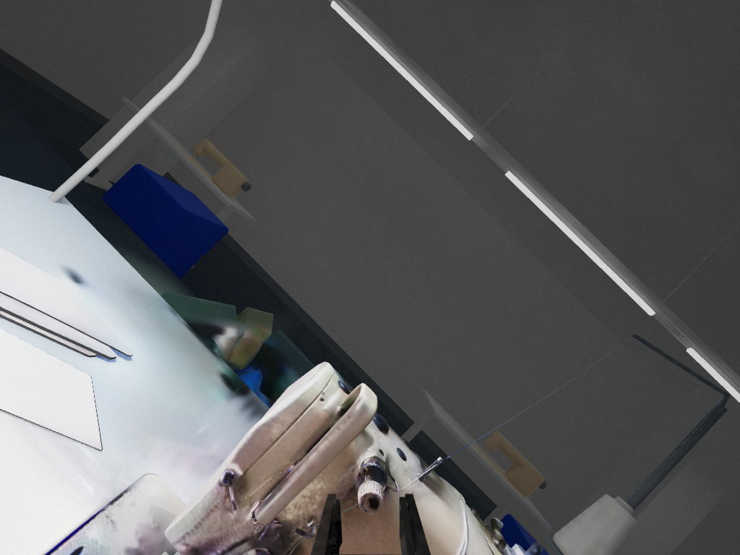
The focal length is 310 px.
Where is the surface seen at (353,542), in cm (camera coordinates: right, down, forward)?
(-1.0, 15.9, 18.5)

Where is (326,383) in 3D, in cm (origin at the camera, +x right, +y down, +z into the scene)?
(-3.0, 7.3, 21.2)

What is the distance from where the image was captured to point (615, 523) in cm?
44.7

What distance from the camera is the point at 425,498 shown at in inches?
7.87

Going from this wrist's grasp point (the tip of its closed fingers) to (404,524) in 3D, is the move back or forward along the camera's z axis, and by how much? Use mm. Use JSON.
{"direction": "back", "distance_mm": 18}

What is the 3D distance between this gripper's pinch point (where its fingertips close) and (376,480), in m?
0.021

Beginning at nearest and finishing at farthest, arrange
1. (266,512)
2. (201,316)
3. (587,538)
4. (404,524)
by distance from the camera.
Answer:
(404,524) → (266,512) → (587,538) → (201,316)

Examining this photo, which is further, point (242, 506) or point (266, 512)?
point (242, 506)

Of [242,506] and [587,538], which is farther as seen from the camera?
[587,538]

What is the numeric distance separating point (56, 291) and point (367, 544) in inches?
18.06

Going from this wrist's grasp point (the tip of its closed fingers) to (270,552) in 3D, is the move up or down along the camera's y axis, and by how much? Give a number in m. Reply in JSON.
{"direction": "down", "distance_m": 0.046}

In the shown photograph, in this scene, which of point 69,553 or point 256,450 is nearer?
point 256,450

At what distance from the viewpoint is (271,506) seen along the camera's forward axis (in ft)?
0.544

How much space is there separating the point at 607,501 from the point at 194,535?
1.879 feet

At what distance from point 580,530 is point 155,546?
1.823ft

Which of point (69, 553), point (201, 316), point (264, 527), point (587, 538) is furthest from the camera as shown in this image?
point (201, 316)

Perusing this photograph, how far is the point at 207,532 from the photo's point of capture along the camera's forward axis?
0.621 feet

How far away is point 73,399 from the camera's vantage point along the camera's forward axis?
0.998ft

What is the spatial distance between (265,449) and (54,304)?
0.364 m

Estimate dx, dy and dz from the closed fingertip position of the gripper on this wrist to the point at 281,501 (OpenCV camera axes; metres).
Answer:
(-0.048, 0.004, 0.015)

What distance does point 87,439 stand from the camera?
0.286m

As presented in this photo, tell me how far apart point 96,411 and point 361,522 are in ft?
0.990

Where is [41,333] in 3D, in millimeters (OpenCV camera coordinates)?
(-354, 60, 331)

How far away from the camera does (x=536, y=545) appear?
21.5 cm

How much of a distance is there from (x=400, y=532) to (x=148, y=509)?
0.895 ft

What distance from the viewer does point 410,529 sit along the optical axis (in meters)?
0.131

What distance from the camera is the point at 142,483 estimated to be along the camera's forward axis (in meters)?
0.295
